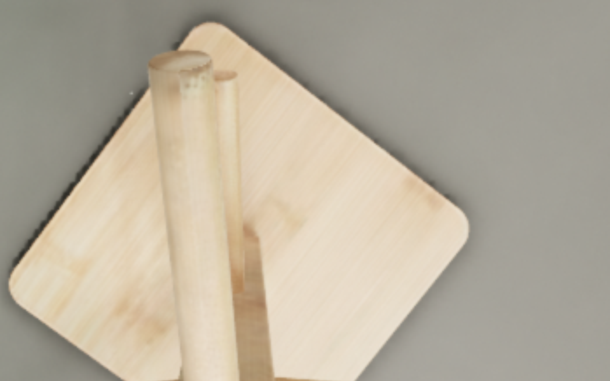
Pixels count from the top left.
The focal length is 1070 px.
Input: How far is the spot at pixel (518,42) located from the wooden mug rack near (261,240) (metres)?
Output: Straight line: 0.15 m.
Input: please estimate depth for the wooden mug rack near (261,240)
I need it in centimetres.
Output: I'd say 49 cm.
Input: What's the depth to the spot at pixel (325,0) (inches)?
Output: About 19 in from the camera.
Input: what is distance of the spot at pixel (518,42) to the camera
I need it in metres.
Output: I'd estimate 0.50 m.
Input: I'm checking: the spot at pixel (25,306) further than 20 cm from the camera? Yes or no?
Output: Yes.
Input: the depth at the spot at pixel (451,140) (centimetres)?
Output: Estimated at 51 cm.
